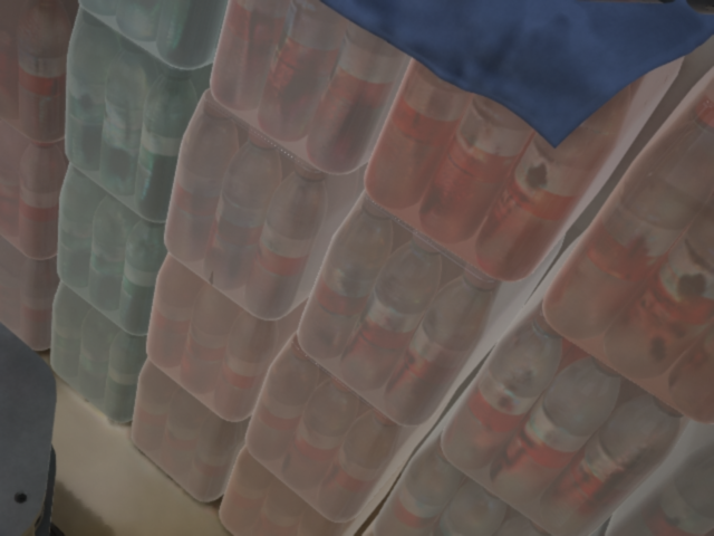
**If I'm looking through this camera, how far away is pixel 577,115? (in millimeters) Spell it out.**
Five hundred eighty-five millimetres.

**What distance separates pixel 23,421 from the camera? (in millimeters) Spell it out.**
Seven hundred seventy-seven millimetres.

**What depth would a depth sensor at the camera report for pixel 617,76? (in millimeters) Spell it out.**
Five hundred sixty millimetres.

**Pixel 428,9 is how far from pixel 23,421? (in millimeters) Spell it out.**
Five hundred fifty-one millimetres.

**Pixel 428,9 closer than 300 millimetres to the lens? Yes or no?**
No.

**Find the distance between pixel 667,31 and the camera. (in millimeters) Spell it out.**
Five hundred seventy-two millimetres.

**Next, the distance between pixel 617,76 and pixel 667,31. (in millimeters) Spell it out.**
Fifty-five millimetres.

